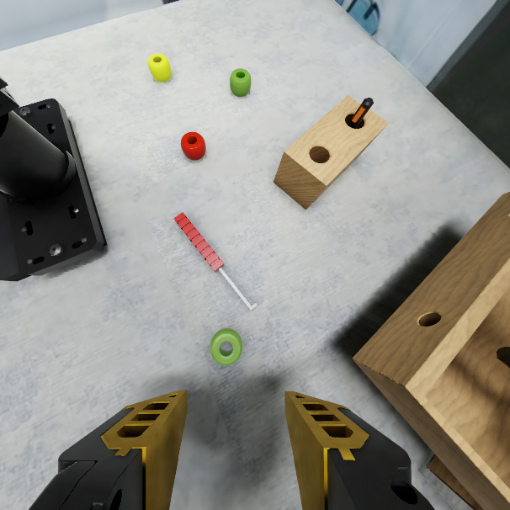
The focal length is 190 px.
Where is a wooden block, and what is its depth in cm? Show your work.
Position in the image: (310, 180)
Edge pixels: (308, 129), (347, 168)
Apparent size = sqrt((347 - 308)^2 + (168 - 129)^2) = 55 px
Physical size: about 5.3 cm
Depth = focal length * physical size / apparent size = 190 * 5.3 / 55 = 18.3 cm
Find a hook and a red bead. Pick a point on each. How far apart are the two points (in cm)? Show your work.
Hook: pixel (190, 230), depth: about 19.3 cm
Red bead: pixel (193, 147), depth: about 21.2 cm
Offset in the image plane: about 9.3 cm
Depth offset = 21.2 - 19.3 = 1.9 cm
Total distance = sqrt(offset in the image plane^2 + depth offset^2) = sqrt(9.3^2 + 1.9^2) = 9.5 cm
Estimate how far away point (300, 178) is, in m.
0.184
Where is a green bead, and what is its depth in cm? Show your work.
Position in the image: (219, 337)
Edge pixels: (214, 334), (238, 359)
Apparent size = sqrt((238 - 214)^2 + (359 - 334)^2) = 35 px
Physical size: about 2.8 cm
Depth = focal length * physical size / apparent size = 190 * 2.8 / 35 = 15.2 cm
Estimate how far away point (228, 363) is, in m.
0.155
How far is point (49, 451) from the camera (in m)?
0.154
